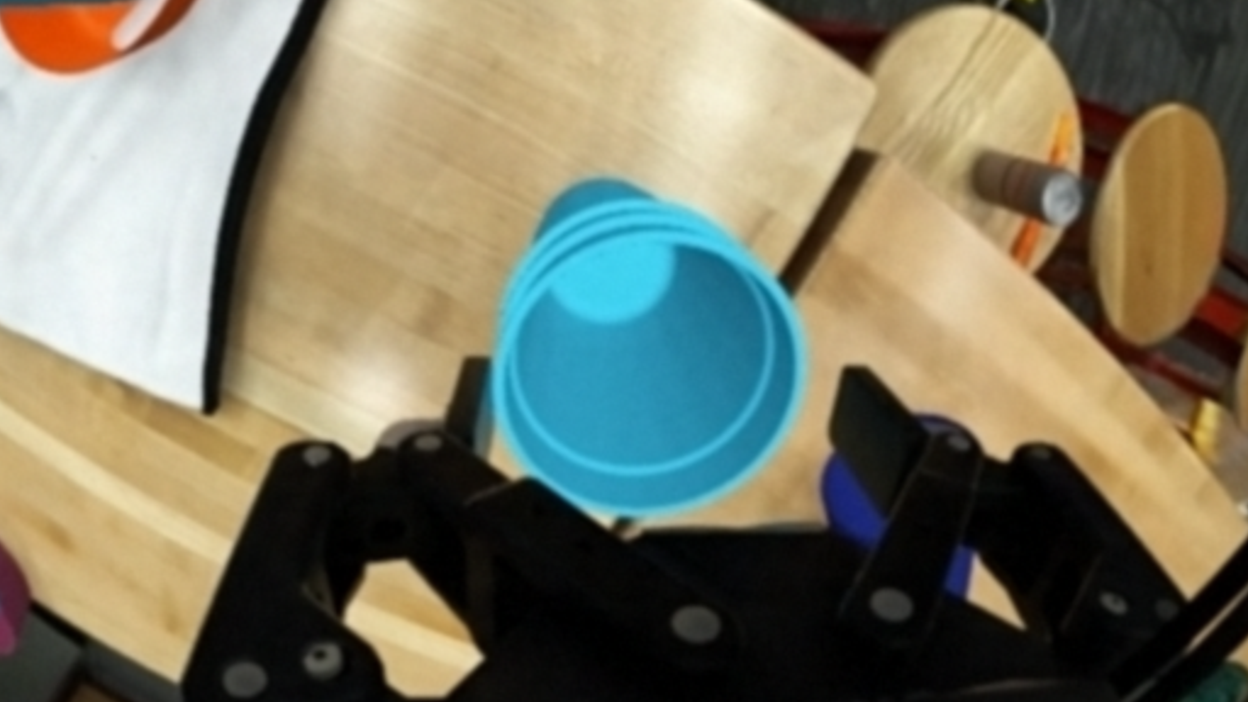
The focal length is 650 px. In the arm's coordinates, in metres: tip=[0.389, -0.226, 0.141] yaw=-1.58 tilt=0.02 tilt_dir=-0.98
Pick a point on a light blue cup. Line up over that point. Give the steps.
Light blue cup: at (647, 320)
Where the gripper would land: (622, 267)
Error right in the image ≈ 0.010 m
Error up in the image ≈ -0.019 m
Image right, in the arm's axes = (cos(yaw), sin(yaw)) = (cos(-1.58), sin(-1.58)) = (-0.009, -1.000)
Image up, in the arm's axes = (-sin(yaw), cos(yaw)) = (1.000, -0.009)
Move = error right * image right + error up * image up = 0.010 * (-0.009, -1.000) + (-0.019) * (1.000, -0.009) = (-0.019, -0.010) m
Goal = tip + move = (0.389, -0.226) + (-0.019, -0.010) = (0.370, -0.236) m
Distance to move = sqrt((-0.019)^2 + (-0.010)^2) = 0.021 m
Lined up already (within 0.02 m)? 0.021 >= 0.02, so no
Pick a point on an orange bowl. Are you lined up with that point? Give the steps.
Orange bowl: at (69, 49)
Where the gripper would land: (622, 267)
Error right in the image ≈ -0.254 m
Error up in the image ≈ 0.099 m
Image right, in the arm's axes = (cos(yaw), sin(yaw)) = (cos(-1.58), sin(-1.58)) = (-0.009, -1.000)
Image up, in the arm's axes = (-sin(yaw), cos(yaw)) = (1.000, -0.009)
Move = error right * image right + error up * image up = -0.254 * (-0.009, -1.000) + 0.099 * (1.000, -0.009) = (0.101, 0.253) m
Goal = tip + move = (0.389, -0.226) + (0.101, 0.253) = (0.490, 0.027) m
Distance to move = sqrt(0.101^2 + 0.253^2) = 0.272 m
Lined up (within 0.02 m)? 0.272 >= 0.02, so no
